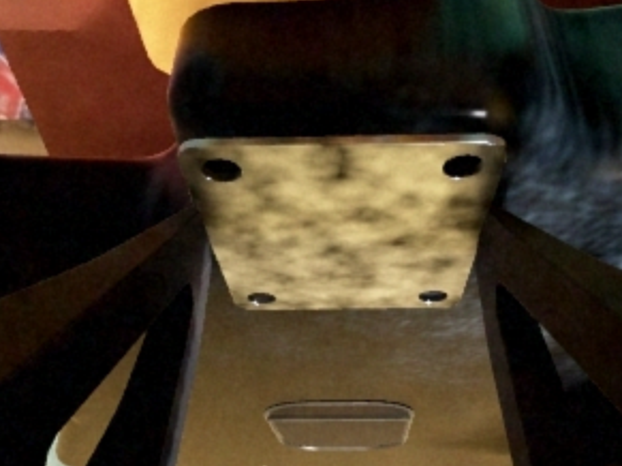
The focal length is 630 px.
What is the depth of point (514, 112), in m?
0.09
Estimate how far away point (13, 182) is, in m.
0.16
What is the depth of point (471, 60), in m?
0.09
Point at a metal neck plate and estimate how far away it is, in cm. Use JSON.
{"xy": [379, 212], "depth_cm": 11.0}
